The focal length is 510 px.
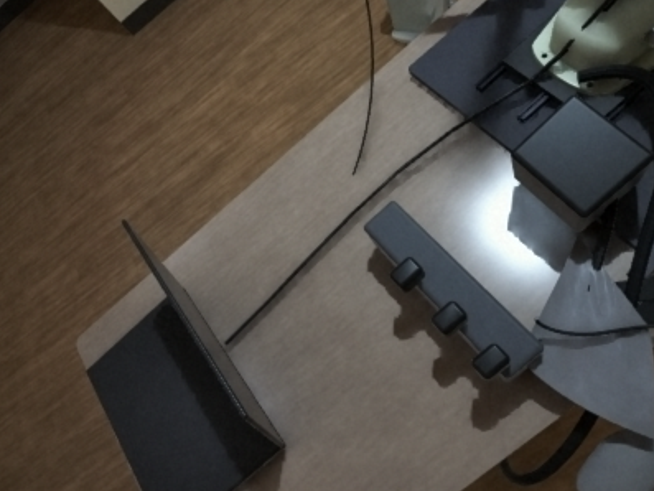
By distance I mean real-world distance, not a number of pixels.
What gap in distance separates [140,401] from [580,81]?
0.82 m

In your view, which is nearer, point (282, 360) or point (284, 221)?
point (282, 360)

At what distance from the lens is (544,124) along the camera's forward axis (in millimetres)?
651

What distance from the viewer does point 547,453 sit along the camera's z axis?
1.33m

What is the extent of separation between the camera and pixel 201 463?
30.08 inches

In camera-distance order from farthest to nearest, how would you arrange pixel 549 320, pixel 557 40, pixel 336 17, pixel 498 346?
pixel 336 17 > pixel 557 40 > pixel 549 320 > pixel 498 346

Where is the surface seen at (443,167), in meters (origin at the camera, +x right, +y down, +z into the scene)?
(0.181, -0.121, 0.824)

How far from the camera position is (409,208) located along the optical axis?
819 millimetres

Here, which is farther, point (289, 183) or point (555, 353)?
point (289, 183)

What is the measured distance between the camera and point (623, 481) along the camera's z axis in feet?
2.02

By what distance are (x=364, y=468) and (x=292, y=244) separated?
0.37 metres

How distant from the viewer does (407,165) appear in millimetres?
821

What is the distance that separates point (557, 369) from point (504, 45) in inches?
20.07

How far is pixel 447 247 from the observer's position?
0.78 m

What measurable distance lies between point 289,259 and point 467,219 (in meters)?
0.29

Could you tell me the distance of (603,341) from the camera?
25.28 inches

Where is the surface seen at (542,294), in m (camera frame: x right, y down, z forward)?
(0.292, 0.068, 0.715)
